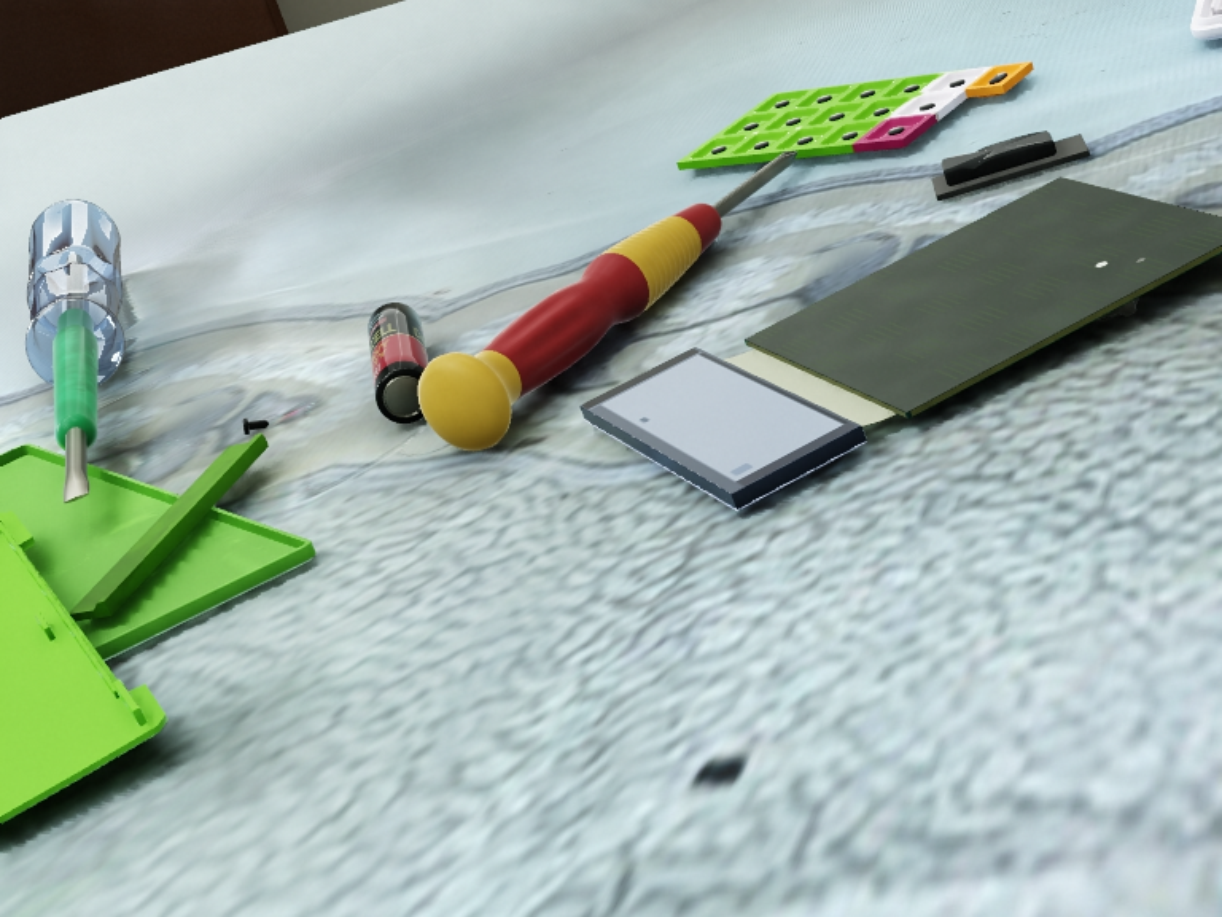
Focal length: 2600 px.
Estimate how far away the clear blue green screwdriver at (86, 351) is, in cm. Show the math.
Real size ≈ 2.0 cm
Edges: (25, 351), (123, 351)
Size in the image = 123 - 25 = 98 px
Distance from the camera = focal length * real size / size in the image = 2600 * 2.0 / 98 = 53.1 cm
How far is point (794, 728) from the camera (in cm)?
31.1
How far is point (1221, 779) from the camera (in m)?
0.271
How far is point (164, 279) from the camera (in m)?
0.604
